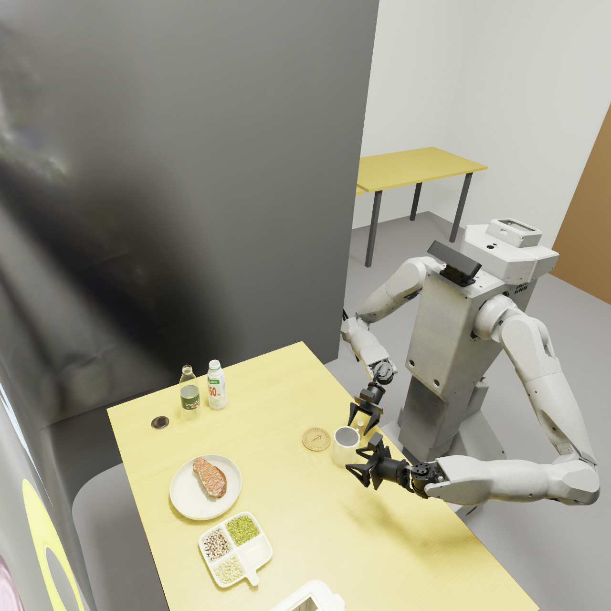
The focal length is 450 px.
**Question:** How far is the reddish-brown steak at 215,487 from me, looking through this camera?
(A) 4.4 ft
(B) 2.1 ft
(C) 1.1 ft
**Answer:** A

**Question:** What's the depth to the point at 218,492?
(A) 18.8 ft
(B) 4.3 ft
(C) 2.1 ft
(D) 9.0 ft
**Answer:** B

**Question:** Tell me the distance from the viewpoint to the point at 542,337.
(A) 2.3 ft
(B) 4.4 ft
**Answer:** B

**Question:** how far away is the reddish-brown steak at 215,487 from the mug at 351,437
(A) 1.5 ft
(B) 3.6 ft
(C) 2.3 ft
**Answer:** A

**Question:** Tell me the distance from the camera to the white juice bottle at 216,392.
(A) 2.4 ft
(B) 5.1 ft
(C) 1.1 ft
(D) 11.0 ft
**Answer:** B

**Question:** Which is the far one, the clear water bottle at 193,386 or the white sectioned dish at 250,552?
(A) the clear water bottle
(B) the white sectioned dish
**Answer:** A

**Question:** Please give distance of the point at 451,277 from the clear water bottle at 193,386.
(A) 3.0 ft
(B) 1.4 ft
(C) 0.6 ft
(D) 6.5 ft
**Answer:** A

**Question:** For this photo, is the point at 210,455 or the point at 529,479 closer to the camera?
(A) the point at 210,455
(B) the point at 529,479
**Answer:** B

